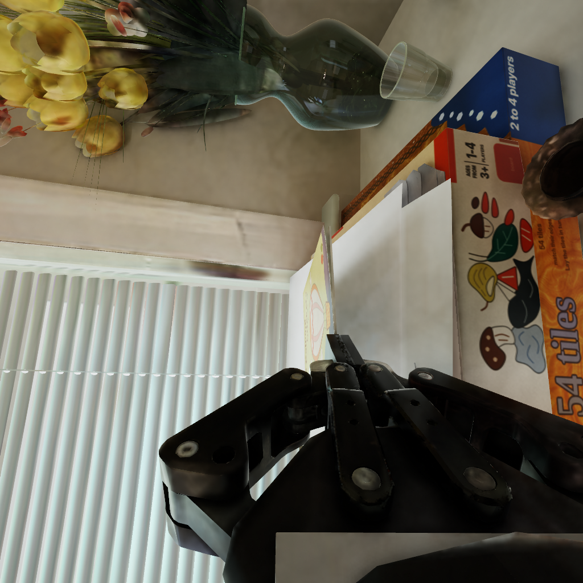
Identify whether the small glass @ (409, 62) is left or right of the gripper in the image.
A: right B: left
A
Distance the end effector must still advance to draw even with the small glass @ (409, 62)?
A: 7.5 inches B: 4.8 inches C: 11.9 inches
A
